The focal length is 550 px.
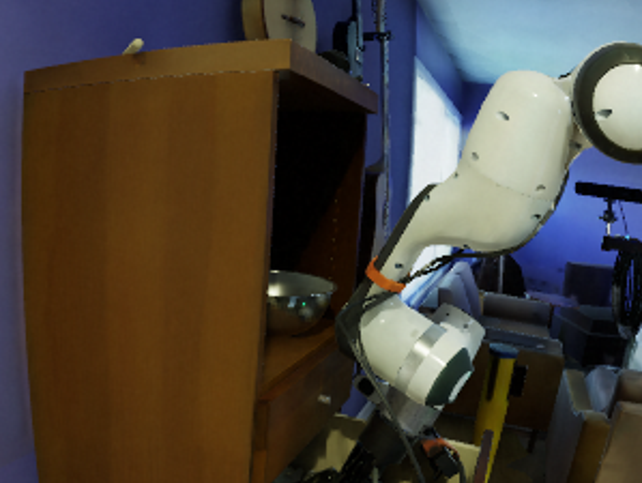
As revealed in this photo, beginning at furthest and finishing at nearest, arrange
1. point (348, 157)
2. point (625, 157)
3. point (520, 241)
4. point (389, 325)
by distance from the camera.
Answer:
point (348, 157), point (389, 325), point (520, 241), point (625, 157)

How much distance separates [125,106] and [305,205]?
385mm

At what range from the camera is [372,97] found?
0.846 metres

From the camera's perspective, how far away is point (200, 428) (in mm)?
621

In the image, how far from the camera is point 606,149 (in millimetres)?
426

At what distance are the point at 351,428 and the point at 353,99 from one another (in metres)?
0.531

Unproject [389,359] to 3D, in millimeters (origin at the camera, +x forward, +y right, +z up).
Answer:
(654, 85, -140)

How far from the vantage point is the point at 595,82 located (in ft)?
1.338

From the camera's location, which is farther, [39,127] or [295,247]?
[295,247]

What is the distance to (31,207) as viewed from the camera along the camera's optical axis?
68.8 cm

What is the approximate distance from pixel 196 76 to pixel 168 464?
47.8cm

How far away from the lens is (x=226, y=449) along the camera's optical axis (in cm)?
61.1

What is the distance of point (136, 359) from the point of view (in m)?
0.646

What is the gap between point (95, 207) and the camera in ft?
2.120

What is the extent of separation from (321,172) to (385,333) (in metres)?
0.346

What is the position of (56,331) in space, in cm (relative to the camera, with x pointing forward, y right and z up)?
(69.3, -36.3, -12.1)

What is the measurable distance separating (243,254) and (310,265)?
0.361m

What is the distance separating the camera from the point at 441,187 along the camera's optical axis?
1.924ft

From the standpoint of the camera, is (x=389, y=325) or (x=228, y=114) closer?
(x=228, y=114)

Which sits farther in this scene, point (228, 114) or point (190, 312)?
point (190, 312)

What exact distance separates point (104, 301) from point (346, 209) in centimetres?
42.1

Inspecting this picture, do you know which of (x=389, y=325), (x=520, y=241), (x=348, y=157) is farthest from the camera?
(x=348, y=157)

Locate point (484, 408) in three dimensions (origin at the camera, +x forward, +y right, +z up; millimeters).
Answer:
(1108, 357, -342)
